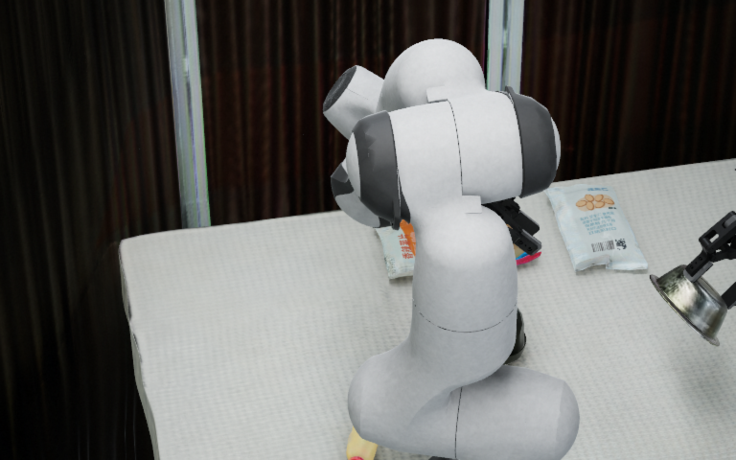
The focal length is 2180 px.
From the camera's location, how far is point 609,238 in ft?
10.411

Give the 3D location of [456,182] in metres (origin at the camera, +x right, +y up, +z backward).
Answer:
(0.089, 0.048, -2.196)

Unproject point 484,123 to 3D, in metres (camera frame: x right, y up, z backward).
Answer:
(0.118, 0.108, -2.198)

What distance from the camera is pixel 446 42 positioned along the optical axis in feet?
7.495

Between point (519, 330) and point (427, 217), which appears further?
point (519, 330)

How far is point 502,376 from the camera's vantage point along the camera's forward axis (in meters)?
2.377

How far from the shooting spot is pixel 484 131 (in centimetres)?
219.4

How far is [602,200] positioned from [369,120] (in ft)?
3.510

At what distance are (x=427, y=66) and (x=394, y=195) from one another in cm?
15.7

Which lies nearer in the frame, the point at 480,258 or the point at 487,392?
the point at 480,258

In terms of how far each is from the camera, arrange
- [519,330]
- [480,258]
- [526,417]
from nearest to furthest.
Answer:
1. [480,258]
2. [526,417]
3. [519,330]

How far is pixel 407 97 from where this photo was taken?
2275mm

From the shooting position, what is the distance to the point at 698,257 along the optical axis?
110.75 inches

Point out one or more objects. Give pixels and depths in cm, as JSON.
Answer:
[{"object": "white snack bag", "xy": [602, 222], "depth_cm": 319.1}]

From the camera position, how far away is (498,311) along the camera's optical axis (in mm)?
2231

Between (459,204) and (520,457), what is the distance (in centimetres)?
32.9

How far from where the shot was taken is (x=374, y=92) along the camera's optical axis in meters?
2.630

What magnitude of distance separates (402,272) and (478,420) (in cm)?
78.6
